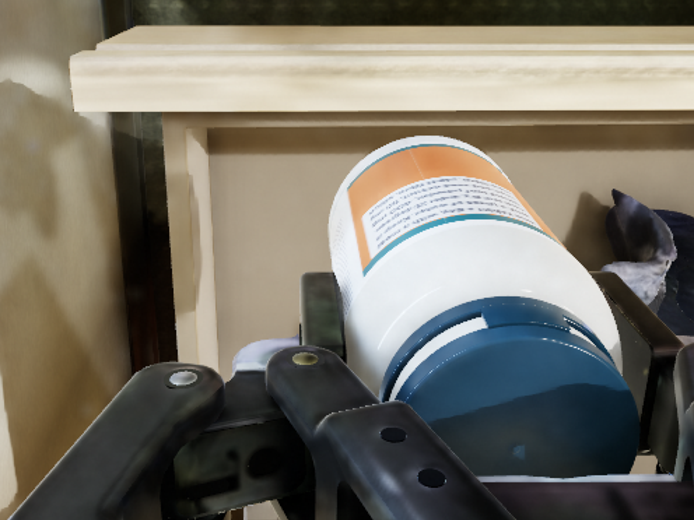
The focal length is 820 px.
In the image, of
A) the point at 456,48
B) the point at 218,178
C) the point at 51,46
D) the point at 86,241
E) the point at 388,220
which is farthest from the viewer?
the point at 86,241

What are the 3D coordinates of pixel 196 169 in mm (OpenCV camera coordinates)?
(-61, -36, 333)

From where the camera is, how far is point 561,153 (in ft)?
1.332

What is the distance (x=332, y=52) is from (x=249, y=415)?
0.621 feet

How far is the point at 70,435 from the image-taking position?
659 millimetres

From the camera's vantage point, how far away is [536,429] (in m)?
0.126

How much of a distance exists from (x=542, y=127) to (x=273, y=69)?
0.574 feet

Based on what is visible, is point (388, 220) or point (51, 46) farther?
point (51, 46)

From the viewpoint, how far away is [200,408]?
0.114 m

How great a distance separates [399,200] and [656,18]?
87.9 cm

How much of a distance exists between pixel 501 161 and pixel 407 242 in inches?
10.47

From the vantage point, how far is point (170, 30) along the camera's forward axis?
371 mm

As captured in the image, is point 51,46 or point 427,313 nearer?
point 427,313

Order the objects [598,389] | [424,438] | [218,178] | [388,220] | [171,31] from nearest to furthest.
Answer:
1. [424,438]
2. [598,389]
3. [388,220]
4. [171,31]
5. [218,178]

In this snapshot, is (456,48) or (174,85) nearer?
(174,85)

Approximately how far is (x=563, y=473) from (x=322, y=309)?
0.163 feet

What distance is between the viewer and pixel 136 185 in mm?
919

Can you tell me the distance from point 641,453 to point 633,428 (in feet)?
0.070

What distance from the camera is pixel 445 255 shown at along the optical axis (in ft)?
0.459

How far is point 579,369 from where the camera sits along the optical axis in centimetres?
12.3

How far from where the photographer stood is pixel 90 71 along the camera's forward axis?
0.267 meters

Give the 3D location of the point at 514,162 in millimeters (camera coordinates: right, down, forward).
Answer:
(81, -47, 406)

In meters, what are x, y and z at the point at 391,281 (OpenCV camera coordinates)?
(0.008, 0.004, 0.142)
